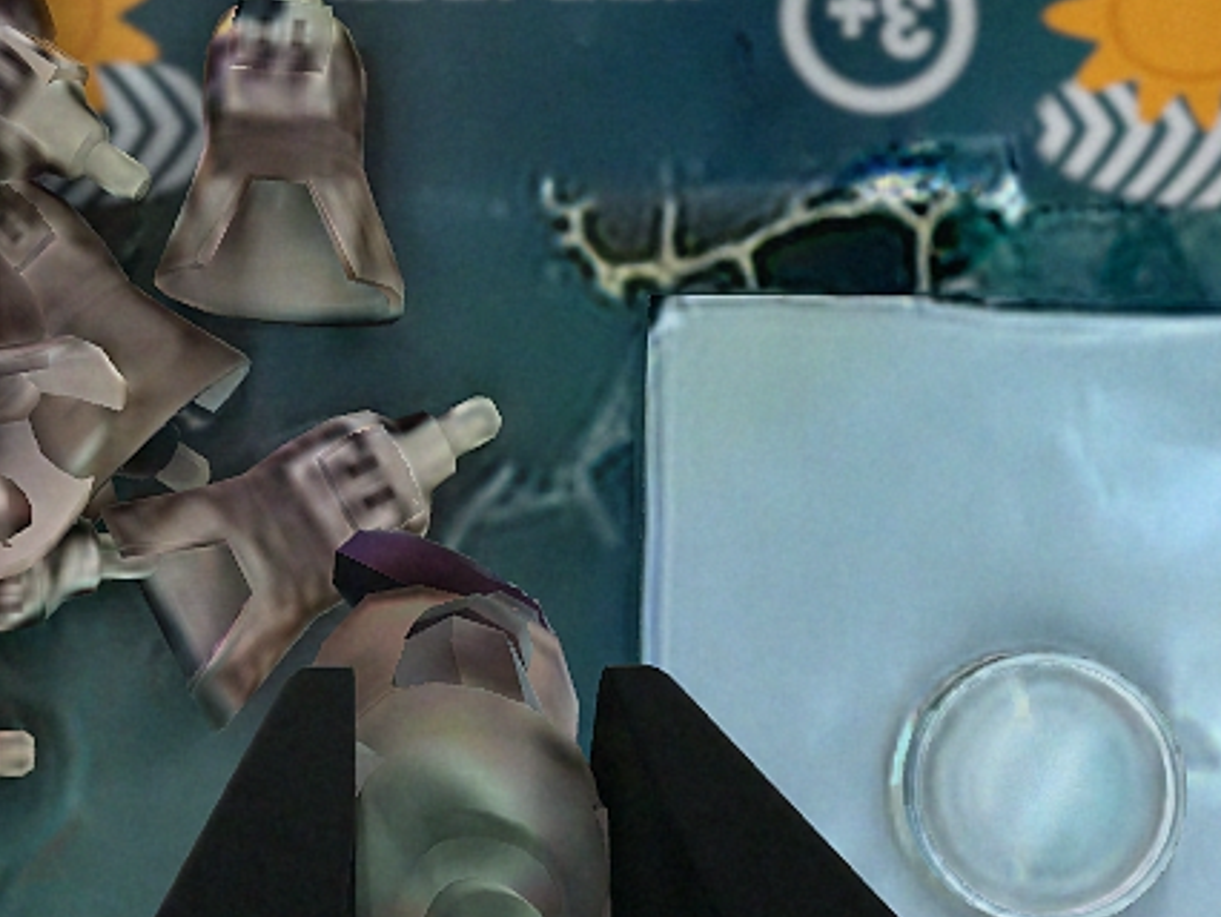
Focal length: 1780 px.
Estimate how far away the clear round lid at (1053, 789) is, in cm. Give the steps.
True span ≈ 3.4 cm
Opposite edges: (902, 789), (1186, 789)
Span in pixels = 1186 − 902 = 284 px
Distance = focal length × true span / span in pixels = 1780 × 3.4 / 284 = 21.3 cm
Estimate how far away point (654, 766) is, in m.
0.08
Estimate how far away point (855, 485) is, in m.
0.23
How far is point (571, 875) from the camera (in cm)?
8.5
